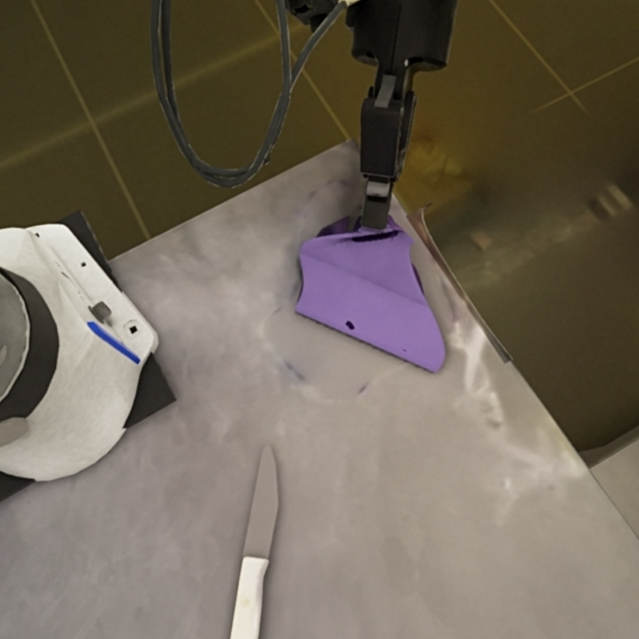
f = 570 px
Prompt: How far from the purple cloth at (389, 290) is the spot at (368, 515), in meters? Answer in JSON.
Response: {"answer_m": 0.179}

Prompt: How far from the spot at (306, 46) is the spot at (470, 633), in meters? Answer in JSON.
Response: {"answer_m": 0.410}

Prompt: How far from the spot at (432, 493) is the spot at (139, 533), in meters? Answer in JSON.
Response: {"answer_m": 0.226}

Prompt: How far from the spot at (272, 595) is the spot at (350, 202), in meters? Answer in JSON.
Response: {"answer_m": 0.330}

